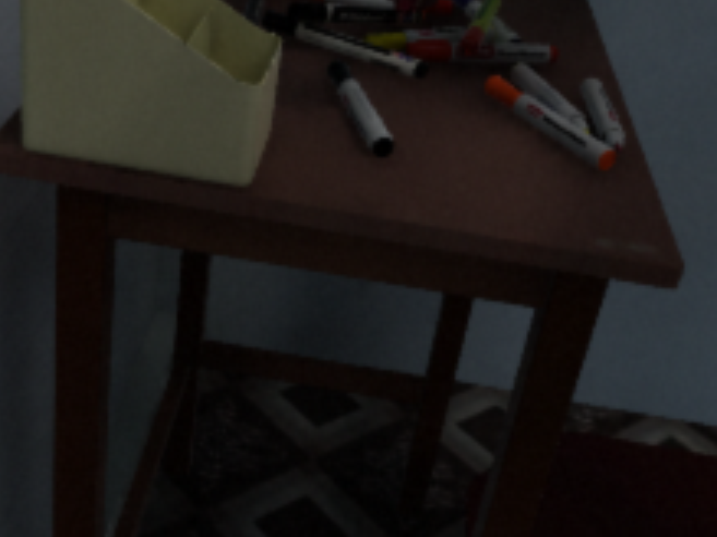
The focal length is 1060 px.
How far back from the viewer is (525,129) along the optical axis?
77.8 cm

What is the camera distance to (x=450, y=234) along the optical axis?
0.640 m

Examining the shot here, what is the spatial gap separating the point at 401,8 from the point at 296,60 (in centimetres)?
16.6

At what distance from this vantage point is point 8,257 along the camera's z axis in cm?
88.2

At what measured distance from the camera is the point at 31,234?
3.073 ft

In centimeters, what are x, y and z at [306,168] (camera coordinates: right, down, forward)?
(-3.4, -6.5, 67.6)

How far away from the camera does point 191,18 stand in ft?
2.211

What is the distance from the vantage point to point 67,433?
0.796 metres

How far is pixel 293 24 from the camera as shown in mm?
854

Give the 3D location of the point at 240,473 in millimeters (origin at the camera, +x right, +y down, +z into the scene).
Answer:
(-170, 289, 1525)

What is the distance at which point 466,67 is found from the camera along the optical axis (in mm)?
867
